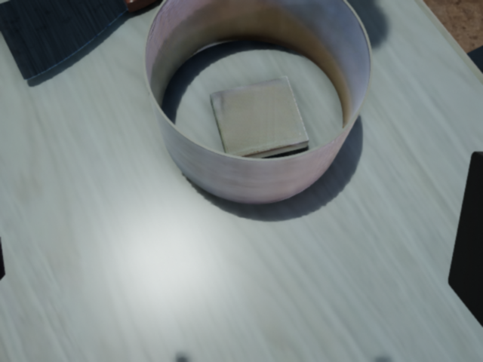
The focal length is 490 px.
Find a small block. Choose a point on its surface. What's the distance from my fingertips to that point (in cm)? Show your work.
Where the fingertips would meet: pixel (232, 213), depth ~ 9.5 cm
Small block: pixel (277, 123), depth ~ 28.6 cm
Forward = object depth - fingertip depth = 28.6 - 9.5 = 19.1 cm
Right of the fingertips ~ 2.3 cm
Down from the fingertips ~ -4.0 cm
Straight-line distance = sqrt(forward**2 + right**2 + down**2) = sqrt(19.1**2 + 2.3**2 + (-4.0)**2) = 19.6 cm
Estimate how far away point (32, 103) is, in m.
0.299
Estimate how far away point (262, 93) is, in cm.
29.2
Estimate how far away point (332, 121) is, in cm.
29.9
